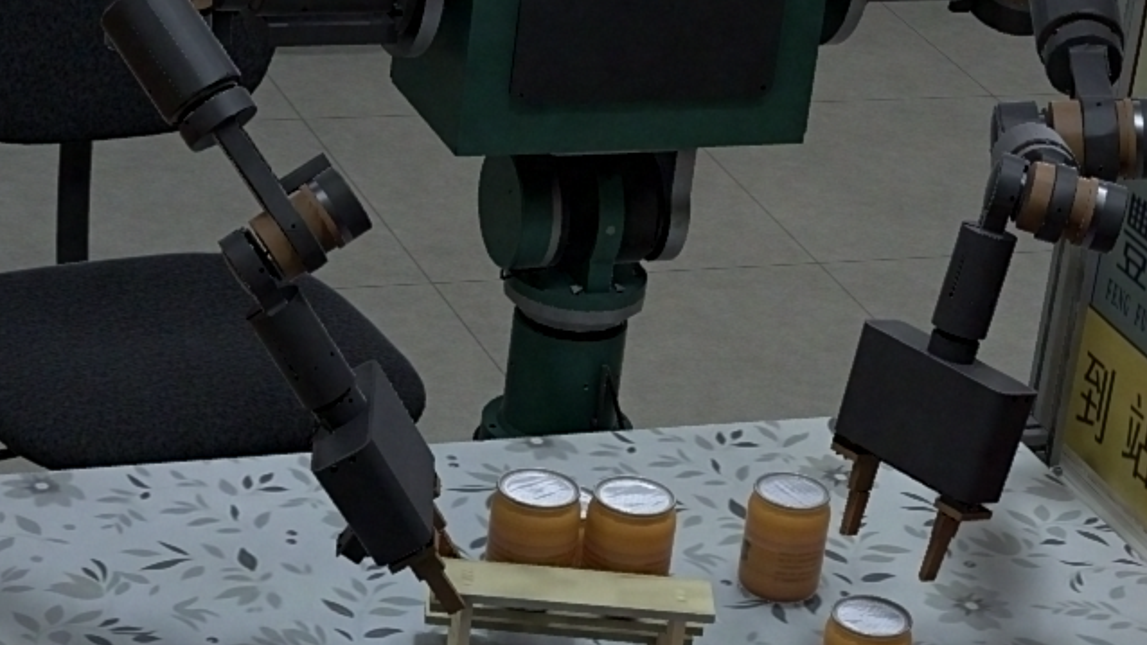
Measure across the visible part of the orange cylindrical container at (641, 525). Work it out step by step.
Actual size: about 6.5 cm
Opposite edges: (586, 519), (675, 530)
Size in the image = sqrt((675 - 586)^2 + (530 - 519)^2) = 90 px
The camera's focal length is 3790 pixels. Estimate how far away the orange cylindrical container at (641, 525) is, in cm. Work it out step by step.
Depth = focal length * actual size / size in the image = 3790 * 6.5 / 90 = 273.7 cm
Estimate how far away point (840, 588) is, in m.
3.030
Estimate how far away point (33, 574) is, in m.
2.881
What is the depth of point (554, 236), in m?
3.208
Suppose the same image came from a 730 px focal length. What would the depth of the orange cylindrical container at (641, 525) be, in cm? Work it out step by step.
Depth = focal length * actual size / size in the image = 730 * 6.5 / 90 = 52.7 cm
